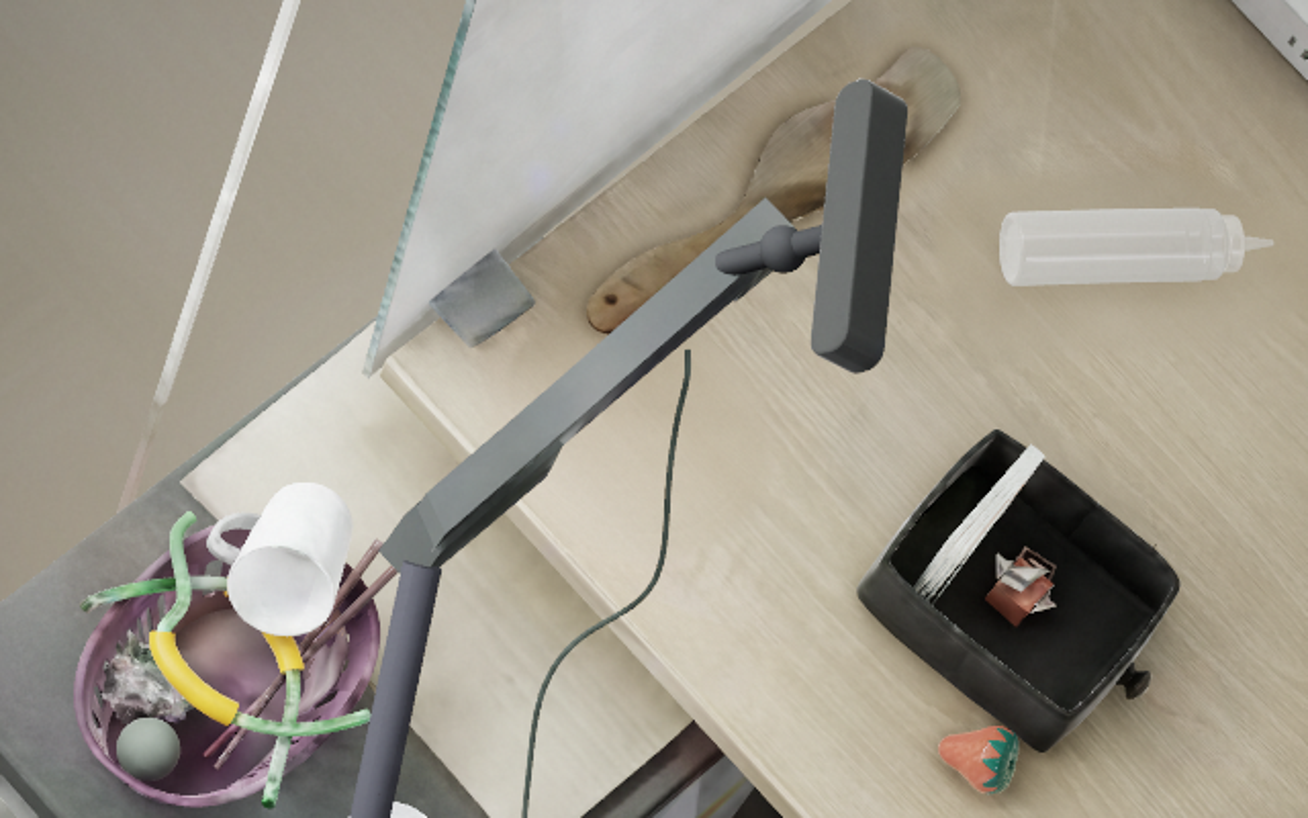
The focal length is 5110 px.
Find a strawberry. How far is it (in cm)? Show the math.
Location: (969, 757)
Edge pixels: (942, 759), (1017, 759)
Apparent span = 1017 - 942 = 75 px
Actual span ≈ 4.9 cm
Distance from the camera = focal length * actual span / apparent span = 5110 * 4.9 / 75 = 333.9 cm
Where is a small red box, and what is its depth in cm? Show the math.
Location: (1020, 594)
Edge pixels: (1014, 625), (1035, 552)
Apparent span = sqrt((1035 - 1014)^2 + (625 - 552)^2) = 76 px
Actual span ≈ 5.1 cm
Distance from the camera = focal length * actual span / apparent span = 5110 * 5.1 / 76 = 342.9 cm
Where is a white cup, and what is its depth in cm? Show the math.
Location: (303, 561)
Edge pixels: (229, 593), (351, 532)
Apparent span = sqrt((351 - 229)^2 + (593 - 532)^2) = 136 px
Actual span ≈ 9.5 cm
Distance from the camera = focal length * actual span / apparent span = 5110 * 9.5 / 136 = 356.9 cm
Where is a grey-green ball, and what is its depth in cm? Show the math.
Location: (148, 759)
Edge pixels: (117, 749), (179, 749)
Apparent span = 179 - 117 = 62 px
Actual span ≈ 4.1 cm
Distance from the camera = focal length * actual span / apparent span = 5110 * 4.1 / 62 = 337.9 cm
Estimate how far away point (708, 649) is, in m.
3.35
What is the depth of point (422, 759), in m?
3.45
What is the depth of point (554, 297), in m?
3.42
